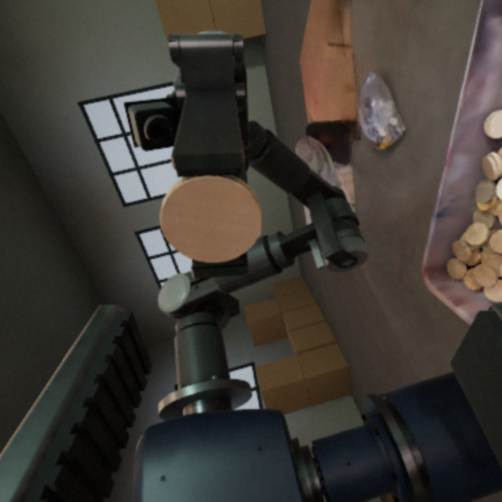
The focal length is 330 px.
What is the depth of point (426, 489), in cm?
47.5
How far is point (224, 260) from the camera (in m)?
0.12
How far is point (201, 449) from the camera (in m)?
0.50
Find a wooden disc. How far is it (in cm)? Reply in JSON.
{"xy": [200, 232], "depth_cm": 11.4}
